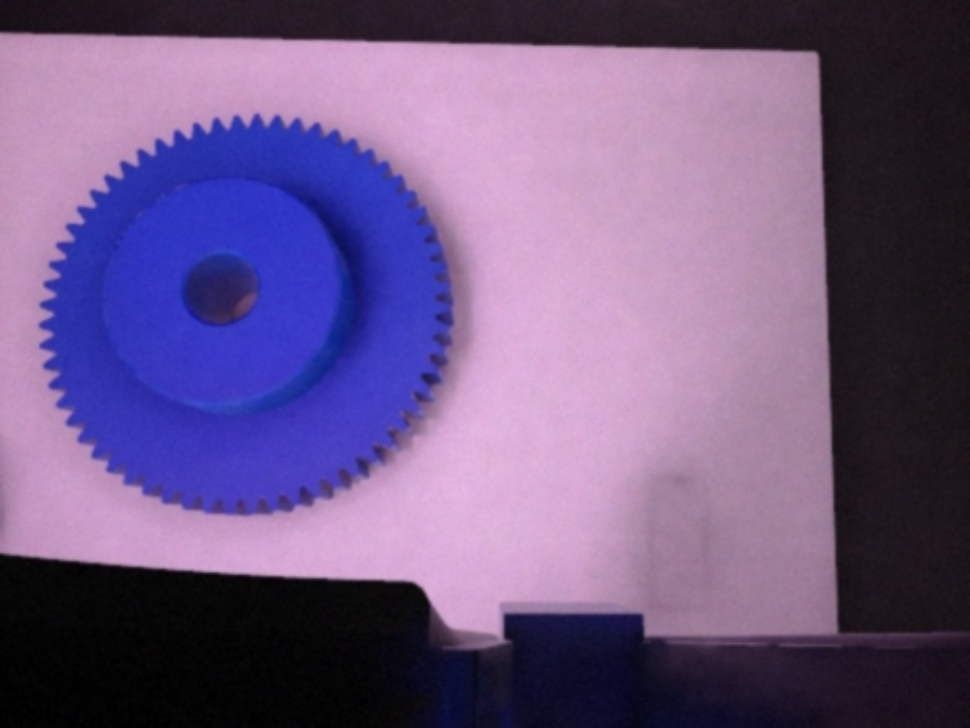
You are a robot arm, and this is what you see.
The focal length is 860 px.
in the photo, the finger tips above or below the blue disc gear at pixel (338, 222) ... Below.
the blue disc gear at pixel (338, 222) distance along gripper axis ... 2.6 inches.
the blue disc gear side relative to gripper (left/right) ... Left.
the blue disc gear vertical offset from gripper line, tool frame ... Up: 1.1 inches.
